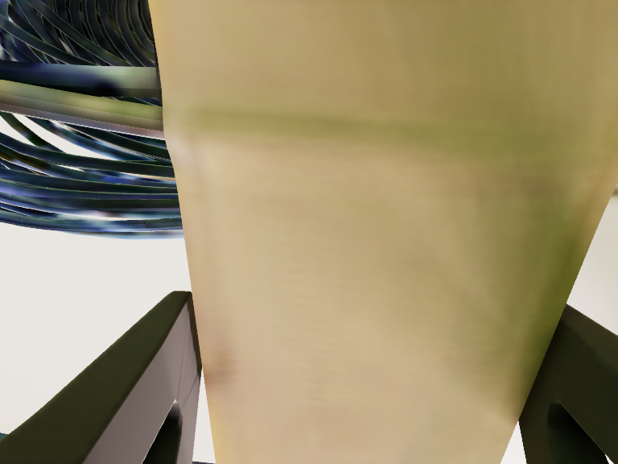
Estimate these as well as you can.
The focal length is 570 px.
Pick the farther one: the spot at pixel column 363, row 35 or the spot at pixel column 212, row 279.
The spot at pixel column 212, row 279.
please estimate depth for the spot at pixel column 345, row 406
8.3 centimetres.
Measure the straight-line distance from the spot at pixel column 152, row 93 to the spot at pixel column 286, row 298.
2.9 centimetres.
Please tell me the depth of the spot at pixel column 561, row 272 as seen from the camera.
6.3 centimetres.
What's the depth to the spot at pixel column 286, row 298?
7.2 centimetres.
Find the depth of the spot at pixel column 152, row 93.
6.1 centimetres.
